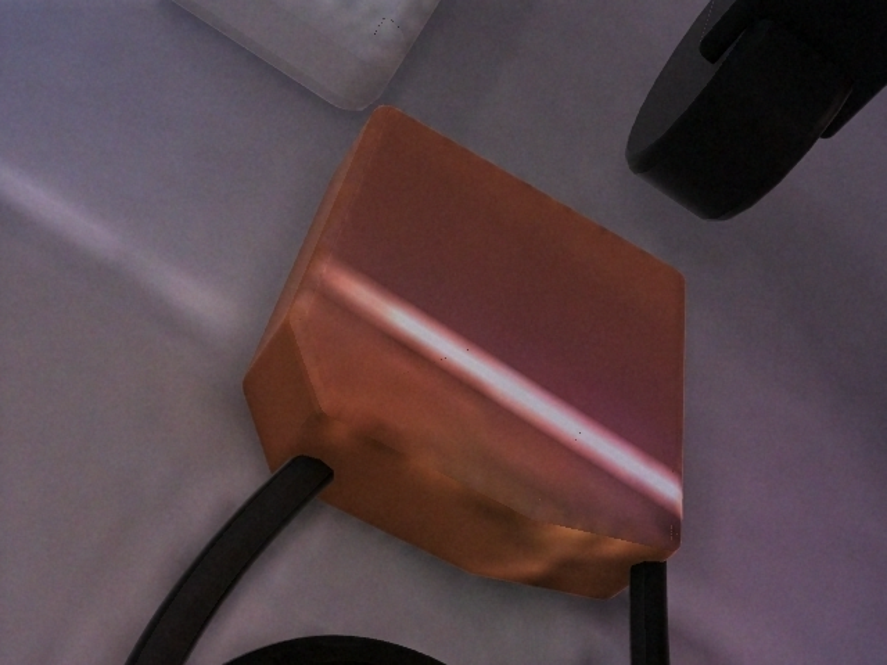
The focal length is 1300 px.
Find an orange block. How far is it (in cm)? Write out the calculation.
Location: (470, 438)
Opposite edges: (291, 271), (683, 463)
Apparent size = √((683 − 291)² + (463 − 271)²) = 436 px
Real size ≈ 9.4 cm
Depth = focal length × real size ÷ apparent size = 1300 × 9.4 ÷ 436 = 28.0 cm
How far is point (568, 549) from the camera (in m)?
0.267
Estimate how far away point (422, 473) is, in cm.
25.3
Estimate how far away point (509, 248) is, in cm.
29.4
